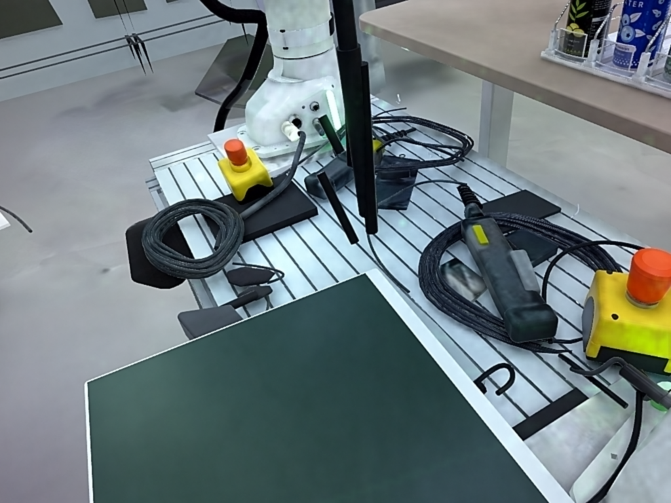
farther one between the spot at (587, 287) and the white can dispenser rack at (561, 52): The white can dispenser rack at (561, 52)
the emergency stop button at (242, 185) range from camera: 76 cm
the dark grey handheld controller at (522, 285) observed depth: 53 cm
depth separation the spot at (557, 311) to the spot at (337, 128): 36 cm
